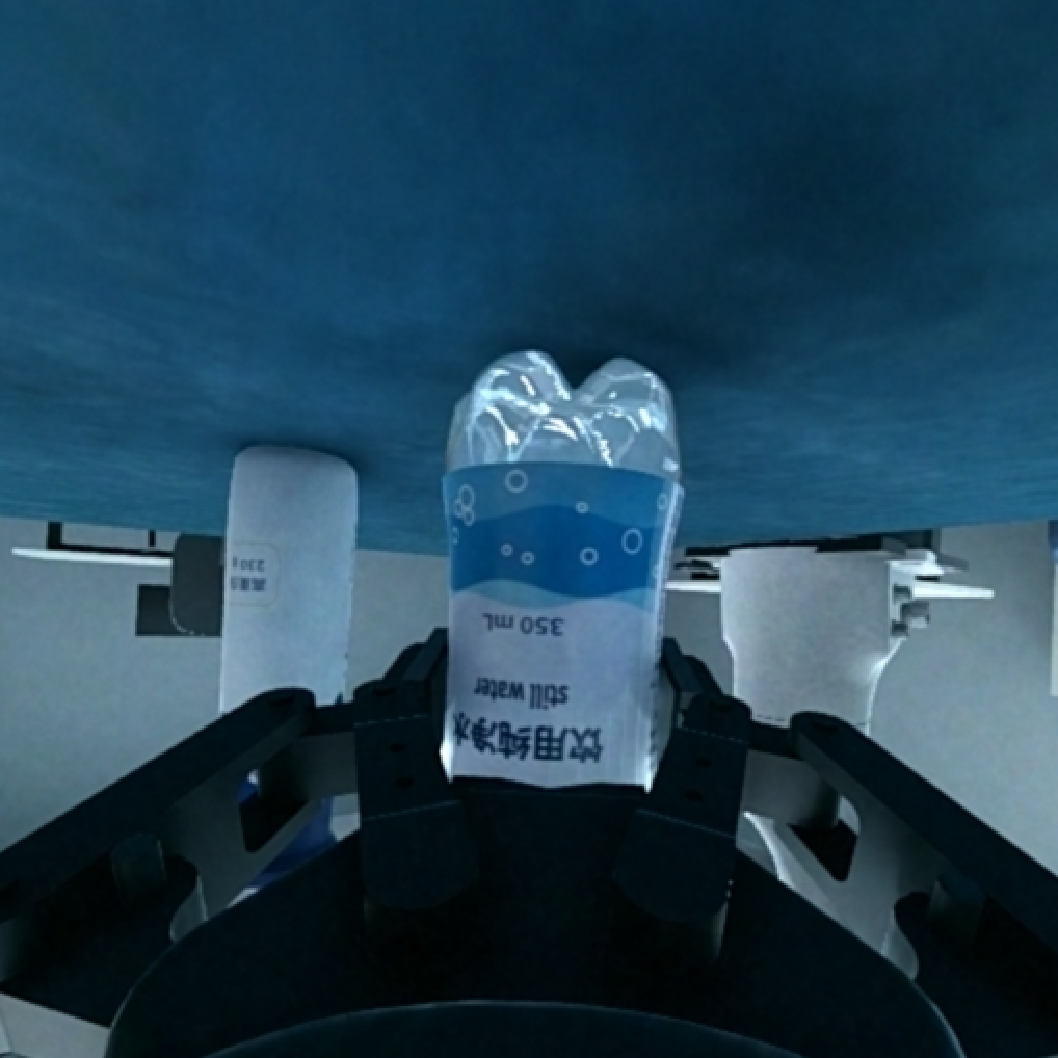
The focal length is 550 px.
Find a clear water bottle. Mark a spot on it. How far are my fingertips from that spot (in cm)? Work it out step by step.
Where the fingertips would meet: at (553, 670), depth ≈ 15.5 cm
Clear water bottle: at (558, 651), depth ≈ 11.9 cm
Forward = object depth − fingertip depth = 11.9 − 15.5 = -3.6 cm
Right of the fingertips ≈ 0.1 cm
Down from the fingertips ≈ -0.9 cm
Distance = √(forward² + right² + down²) = √((-3.6)² + 0.1² + (-0.9)²) = 3.7 cm
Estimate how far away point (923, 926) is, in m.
0.07
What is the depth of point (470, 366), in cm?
13.6
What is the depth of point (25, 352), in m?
0.14
